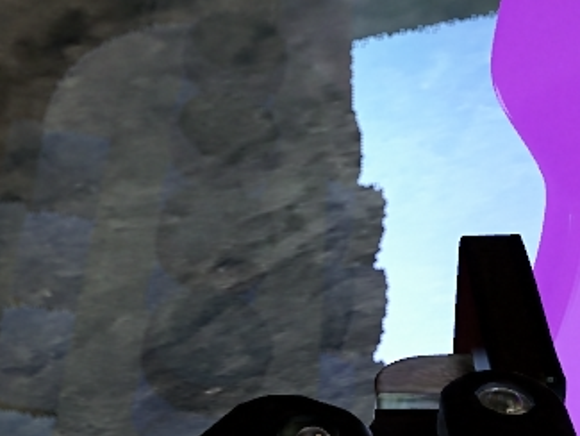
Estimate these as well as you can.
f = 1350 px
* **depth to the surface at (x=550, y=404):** 5 inches
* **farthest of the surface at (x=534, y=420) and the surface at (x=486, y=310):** the surface at (x=486, y=310)
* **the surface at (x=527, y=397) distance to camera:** 5 inches
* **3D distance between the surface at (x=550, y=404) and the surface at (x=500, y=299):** 1 inch
